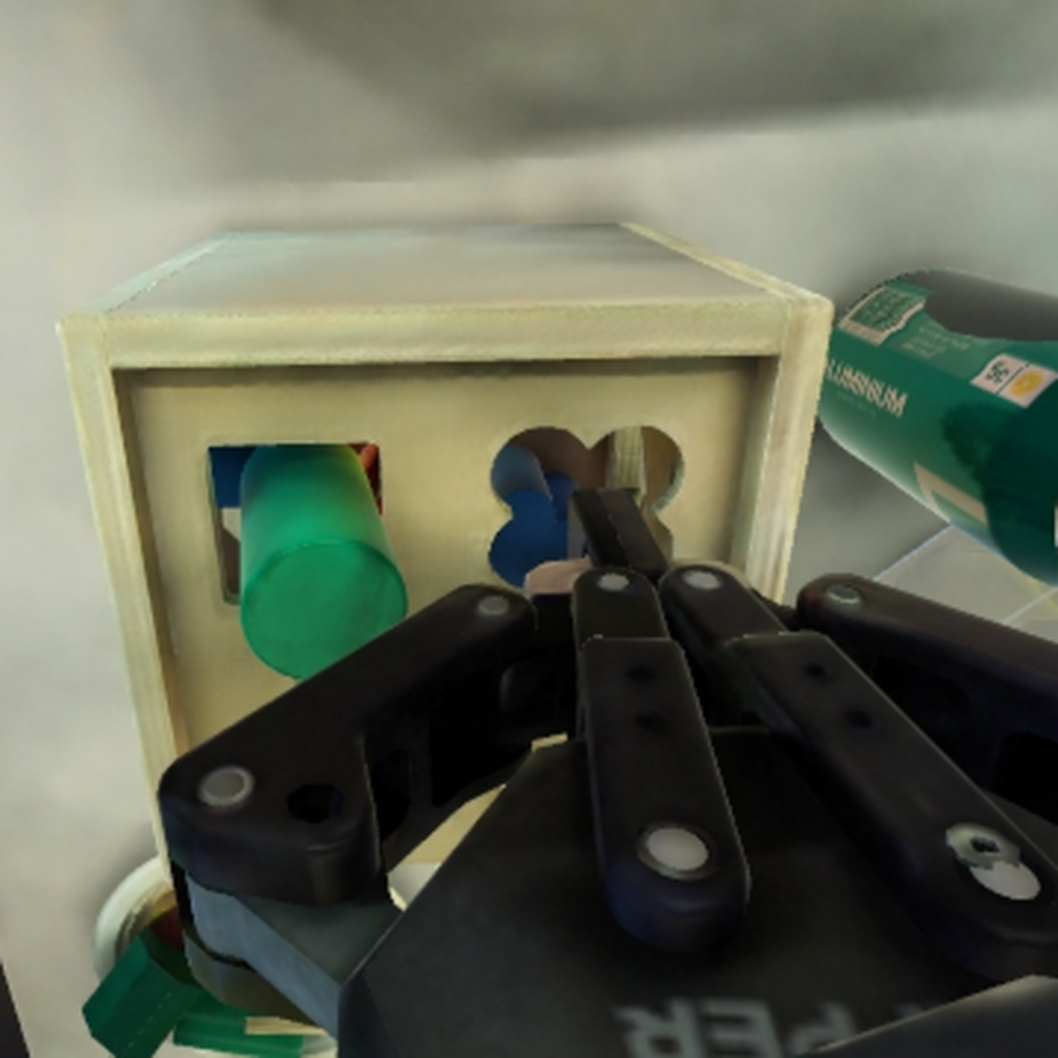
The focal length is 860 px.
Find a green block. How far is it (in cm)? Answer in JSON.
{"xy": [130, 1018], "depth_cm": 37.1}
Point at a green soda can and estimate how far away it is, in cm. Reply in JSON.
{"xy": [1033, 430], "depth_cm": 19.2}
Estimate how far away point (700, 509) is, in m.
0.177
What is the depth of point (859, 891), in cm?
7.6
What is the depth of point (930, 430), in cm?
22.4
